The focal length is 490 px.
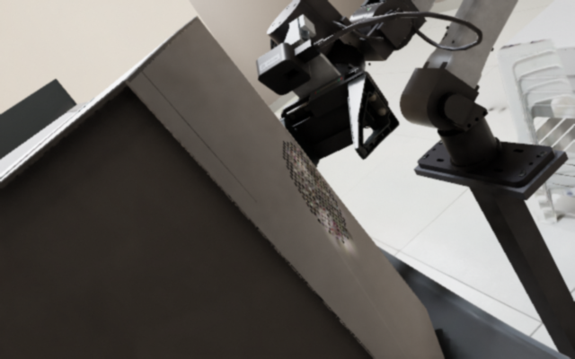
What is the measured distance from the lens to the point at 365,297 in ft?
1.06

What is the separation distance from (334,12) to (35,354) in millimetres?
445

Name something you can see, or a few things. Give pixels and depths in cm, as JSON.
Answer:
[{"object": "white plastic stool", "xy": [570, 109], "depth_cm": 118.8}]

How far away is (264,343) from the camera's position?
0.29 metres

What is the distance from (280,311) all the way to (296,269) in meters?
0.05

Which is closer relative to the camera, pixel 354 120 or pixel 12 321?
pixel 12 321

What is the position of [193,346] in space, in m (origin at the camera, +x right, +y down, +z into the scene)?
(-0.057, 0.101, 0.294)

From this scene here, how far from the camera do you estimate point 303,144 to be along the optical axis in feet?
1.73

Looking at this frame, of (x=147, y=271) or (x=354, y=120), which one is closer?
(x=147, y=271)

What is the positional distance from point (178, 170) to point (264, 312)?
102 millimetres

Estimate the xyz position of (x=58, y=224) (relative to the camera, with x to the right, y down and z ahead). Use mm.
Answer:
(-119, 24, 253)

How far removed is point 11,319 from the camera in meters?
0.28

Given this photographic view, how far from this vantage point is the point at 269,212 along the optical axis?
25.7 centimetres

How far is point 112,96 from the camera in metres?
0.20

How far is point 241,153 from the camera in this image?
270 millimetres

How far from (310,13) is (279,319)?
369 millimetres

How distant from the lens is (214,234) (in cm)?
25.8

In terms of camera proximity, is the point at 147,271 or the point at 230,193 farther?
the point at 147,271
